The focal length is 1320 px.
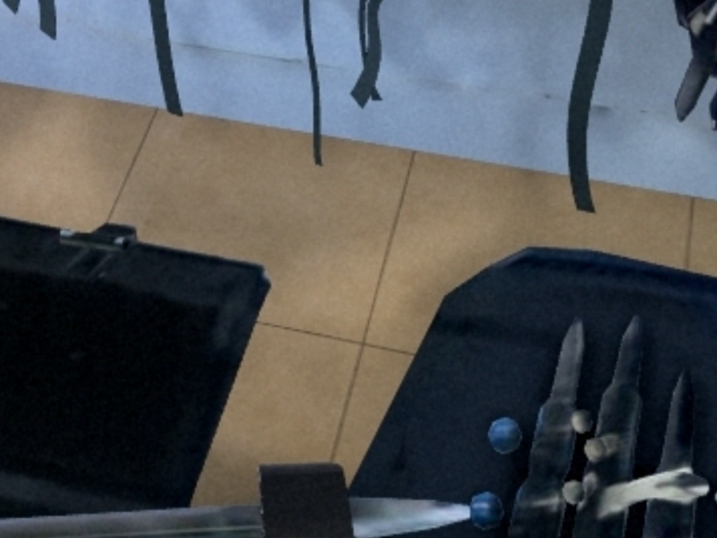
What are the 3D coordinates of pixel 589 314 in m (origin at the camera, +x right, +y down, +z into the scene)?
(0.140, 0.028, 0.827)

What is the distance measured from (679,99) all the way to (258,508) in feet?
1.876

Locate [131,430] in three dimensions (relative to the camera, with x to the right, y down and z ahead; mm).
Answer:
(-114, 81, 657)

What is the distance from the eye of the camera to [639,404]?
764 millimetres

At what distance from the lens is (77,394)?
0.669m

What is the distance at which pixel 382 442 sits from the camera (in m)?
0.763

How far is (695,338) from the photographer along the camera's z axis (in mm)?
818

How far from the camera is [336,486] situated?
1.372ft

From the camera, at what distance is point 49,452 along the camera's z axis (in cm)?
64.7

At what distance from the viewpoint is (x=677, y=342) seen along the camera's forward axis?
81.6 cm

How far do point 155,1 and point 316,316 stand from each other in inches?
20.68

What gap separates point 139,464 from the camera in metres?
0.645

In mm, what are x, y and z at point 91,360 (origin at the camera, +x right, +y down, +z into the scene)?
(-139, 48, 682)

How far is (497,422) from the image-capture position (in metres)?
0.740
